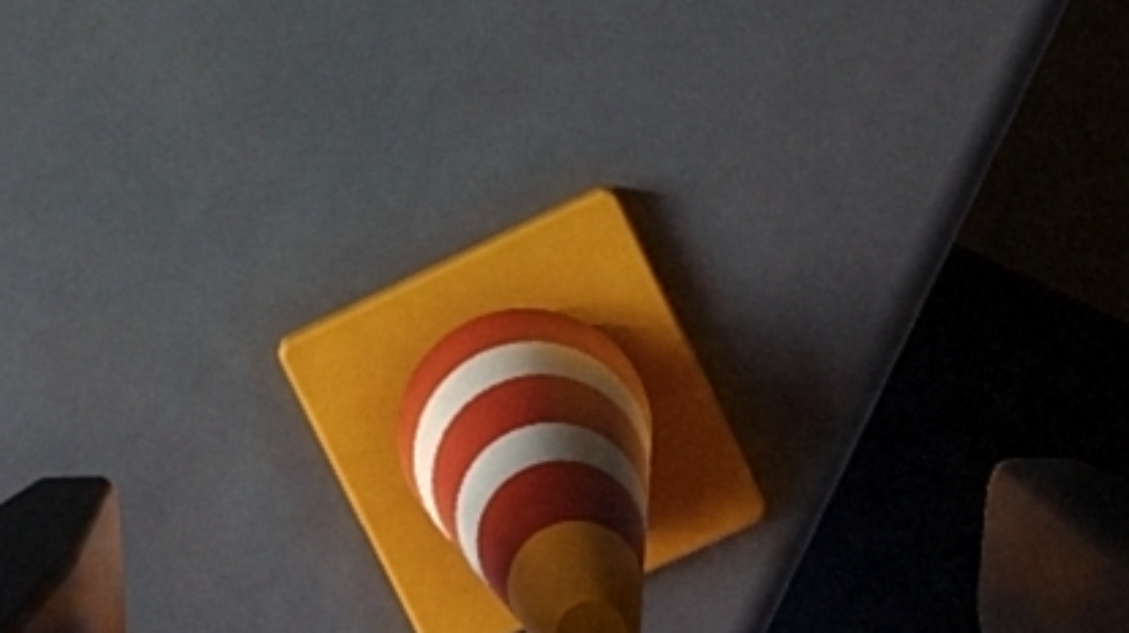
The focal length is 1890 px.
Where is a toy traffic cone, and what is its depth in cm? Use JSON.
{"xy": [557, 394], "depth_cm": 12.5}
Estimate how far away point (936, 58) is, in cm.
14.0
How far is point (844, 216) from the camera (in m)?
0.14
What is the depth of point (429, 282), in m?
0.14
